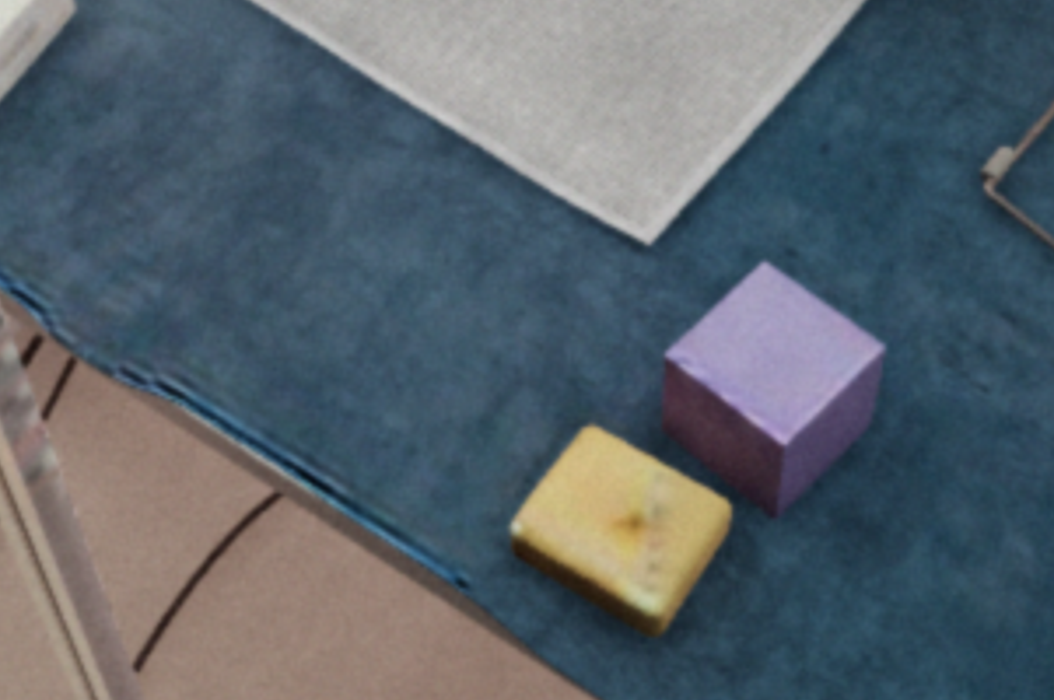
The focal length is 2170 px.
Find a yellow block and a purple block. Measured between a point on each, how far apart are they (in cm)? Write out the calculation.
Yellow block: pixel (604, 519), depth ≈ 99.1 cm
Purple block: pixel (817, 379), depth ≈ 97.9 cm
Gap across the image ≈ 11.5 cm
Depth gap = 99.1 − 97.9 = 1.2 cm
Total distance = √(gap across the image² + depth gap²) = √(11.5² + 1.2²) = 11.6 cm
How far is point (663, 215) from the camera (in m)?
1.116
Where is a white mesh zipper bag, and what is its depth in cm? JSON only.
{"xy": [618, 15], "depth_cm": 121.2}
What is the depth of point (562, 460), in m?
1.014
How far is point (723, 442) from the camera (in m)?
1.004
